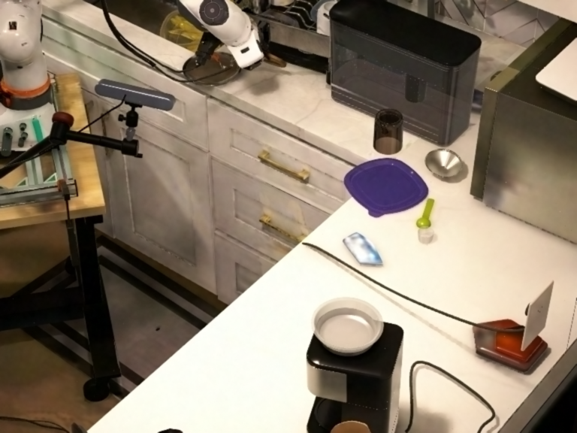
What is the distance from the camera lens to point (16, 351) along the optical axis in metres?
3.974

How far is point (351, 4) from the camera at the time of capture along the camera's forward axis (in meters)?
3.203

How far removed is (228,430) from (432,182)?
2.852 feet

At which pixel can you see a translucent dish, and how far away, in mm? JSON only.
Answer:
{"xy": [361, 330], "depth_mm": 2393}

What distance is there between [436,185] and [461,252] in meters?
0.232

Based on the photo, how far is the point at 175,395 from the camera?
261.7 cm

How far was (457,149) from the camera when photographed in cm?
318.9

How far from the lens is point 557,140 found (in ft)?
9.152

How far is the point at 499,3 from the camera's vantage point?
3.476 meters

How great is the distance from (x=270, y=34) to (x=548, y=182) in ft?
2.984

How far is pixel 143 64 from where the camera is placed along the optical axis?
3.569 m

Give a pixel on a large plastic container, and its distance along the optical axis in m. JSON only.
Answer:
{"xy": [353, 67], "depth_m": 3.215}

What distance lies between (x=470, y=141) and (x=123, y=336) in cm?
135.7

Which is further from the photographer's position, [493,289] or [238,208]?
[238,208]

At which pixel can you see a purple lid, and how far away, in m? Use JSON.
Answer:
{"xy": [367, 184], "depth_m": 3.088}

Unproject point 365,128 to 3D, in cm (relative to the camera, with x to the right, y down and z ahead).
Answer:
(19.1, -21.9, 325.3)

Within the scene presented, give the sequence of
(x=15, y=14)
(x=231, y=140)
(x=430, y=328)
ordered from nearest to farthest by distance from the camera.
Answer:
(x=430, y=328), (x=15, y=14), (x=231, y=140)

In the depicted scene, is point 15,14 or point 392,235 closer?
point 392,235

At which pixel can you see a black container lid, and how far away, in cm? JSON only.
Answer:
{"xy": [374, 17], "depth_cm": 315.7}

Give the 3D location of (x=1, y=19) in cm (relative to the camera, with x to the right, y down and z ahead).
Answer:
(-69.7, -47.9, 318.7)

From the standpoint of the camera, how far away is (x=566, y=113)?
275.2cm
